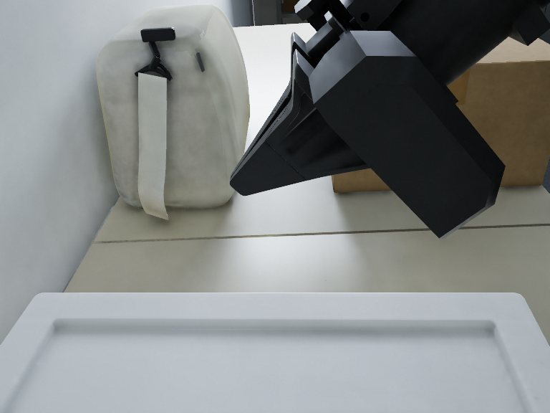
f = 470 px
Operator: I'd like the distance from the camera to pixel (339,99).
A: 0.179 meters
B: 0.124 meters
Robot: B
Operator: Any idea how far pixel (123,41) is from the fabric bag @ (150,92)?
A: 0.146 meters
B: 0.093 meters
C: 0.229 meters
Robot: B
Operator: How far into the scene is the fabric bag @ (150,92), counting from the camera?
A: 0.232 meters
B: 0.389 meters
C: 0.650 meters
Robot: C
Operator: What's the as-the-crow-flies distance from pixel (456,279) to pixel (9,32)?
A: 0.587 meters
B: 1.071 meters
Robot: A
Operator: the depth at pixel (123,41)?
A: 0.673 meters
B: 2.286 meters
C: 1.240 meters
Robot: A
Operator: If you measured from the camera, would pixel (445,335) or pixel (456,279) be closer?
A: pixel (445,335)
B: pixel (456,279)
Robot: A
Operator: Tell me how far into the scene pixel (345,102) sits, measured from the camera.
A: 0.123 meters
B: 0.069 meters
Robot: A
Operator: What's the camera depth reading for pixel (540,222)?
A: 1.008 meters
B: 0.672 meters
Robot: B
